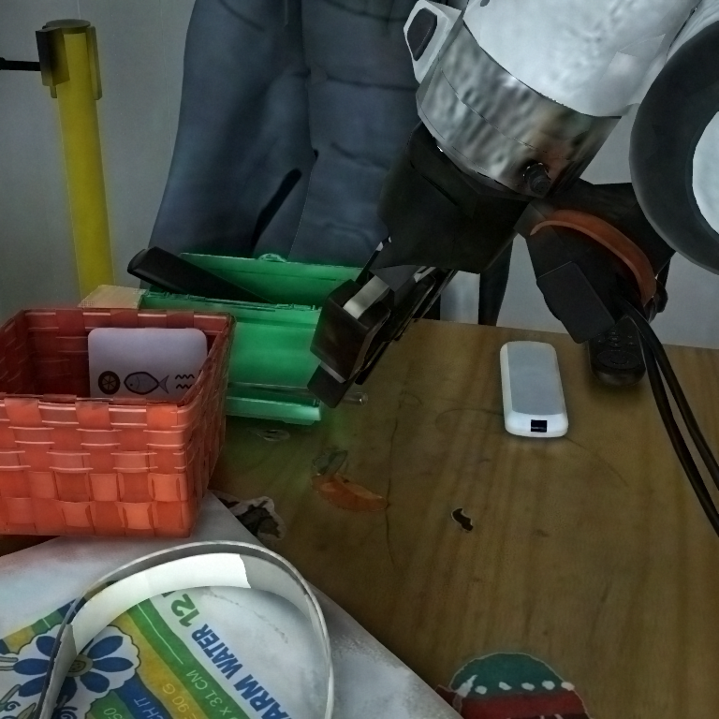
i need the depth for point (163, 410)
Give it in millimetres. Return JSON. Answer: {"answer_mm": 495}
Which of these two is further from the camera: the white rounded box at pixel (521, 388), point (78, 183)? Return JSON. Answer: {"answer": "point (78, 183)"}
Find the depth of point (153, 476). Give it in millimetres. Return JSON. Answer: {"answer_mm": 518}
